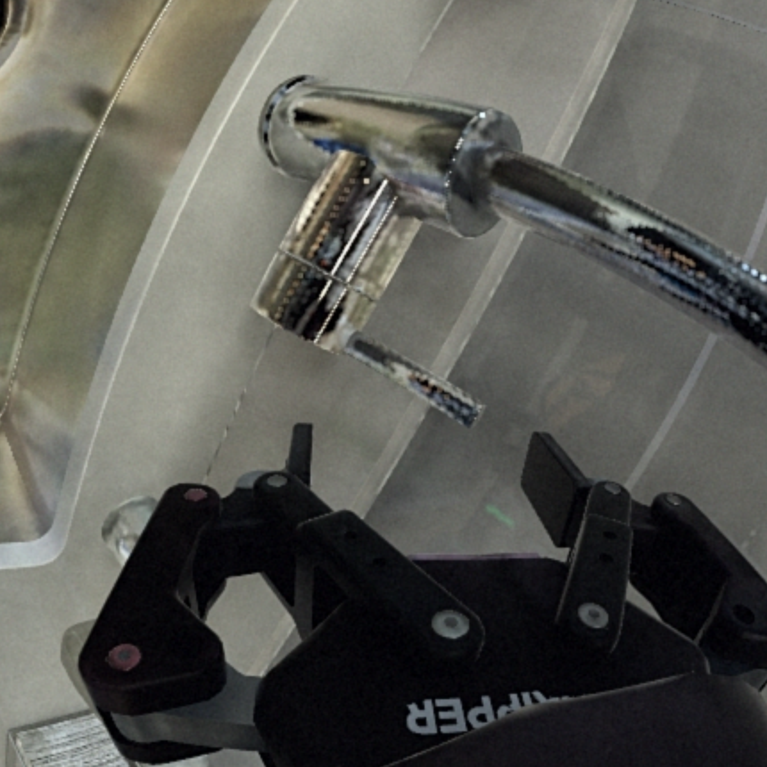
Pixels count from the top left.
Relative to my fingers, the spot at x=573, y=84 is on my right.
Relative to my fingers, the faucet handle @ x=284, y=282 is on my left.
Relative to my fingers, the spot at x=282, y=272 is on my left.
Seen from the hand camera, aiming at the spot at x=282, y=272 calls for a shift up.
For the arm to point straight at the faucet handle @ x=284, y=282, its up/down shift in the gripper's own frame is 5 centimeters up.
